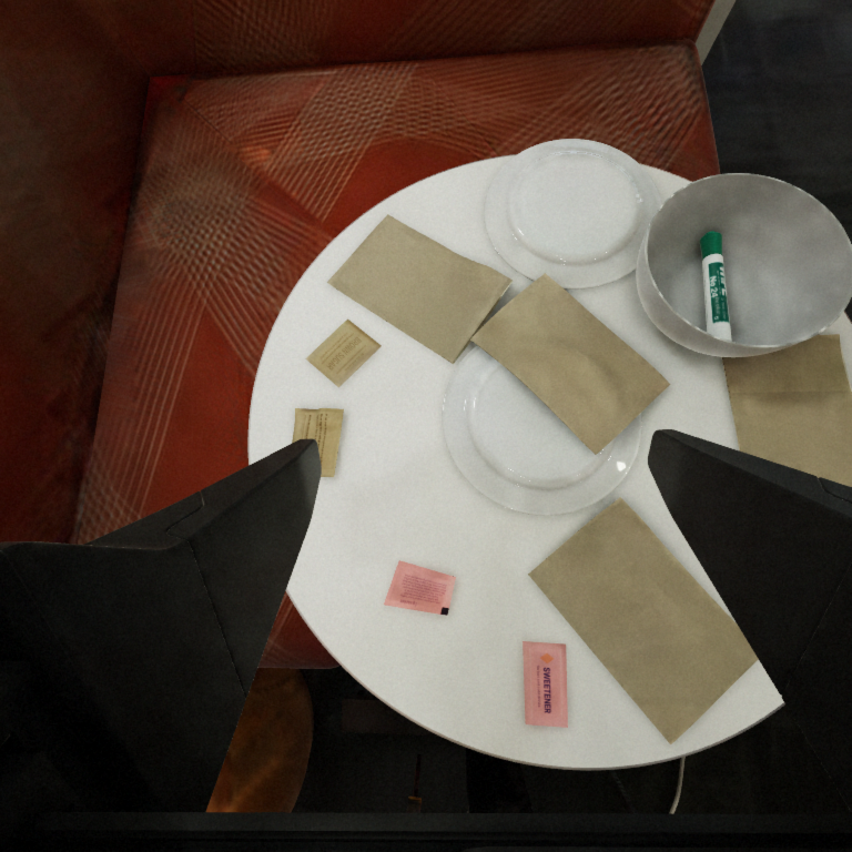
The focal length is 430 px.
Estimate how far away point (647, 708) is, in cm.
34.9
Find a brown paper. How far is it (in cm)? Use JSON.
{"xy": [398, 256], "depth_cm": 46.6}
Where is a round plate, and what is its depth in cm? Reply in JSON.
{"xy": [538, 470], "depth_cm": 39.0}
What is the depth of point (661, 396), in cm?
41.1
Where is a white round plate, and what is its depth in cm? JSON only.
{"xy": [558, 212], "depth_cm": 45.3}
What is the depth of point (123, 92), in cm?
83.4
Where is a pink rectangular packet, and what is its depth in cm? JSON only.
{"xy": [547, 677], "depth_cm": 35.9}
